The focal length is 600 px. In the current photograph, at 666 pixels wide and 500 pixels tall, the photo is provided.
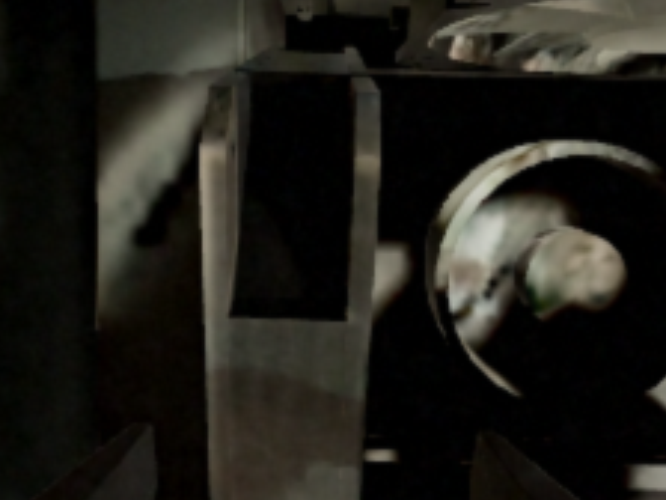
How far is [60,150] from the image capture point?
0.698 feet

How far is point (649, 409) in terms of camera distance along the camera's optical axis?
0.253 m

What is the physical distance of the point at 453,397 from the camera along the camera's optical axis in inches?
10.22

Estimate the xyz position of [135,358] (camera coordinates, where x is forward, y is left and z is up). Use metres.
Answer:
(0.135, 0.043, -0.023)

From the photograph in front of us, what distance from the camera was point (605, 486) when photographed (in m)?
0.276

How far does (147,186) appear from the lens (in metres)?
0.128

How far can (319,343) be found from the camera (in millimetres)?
93

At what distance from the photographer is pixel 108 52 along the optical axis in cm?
12.2

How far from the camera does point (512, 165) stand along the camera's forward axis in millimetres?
196

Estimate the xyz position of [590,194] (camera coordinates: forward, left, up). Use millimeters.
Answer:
(211, -90, 21)

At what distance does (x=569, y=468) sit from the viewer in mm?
274
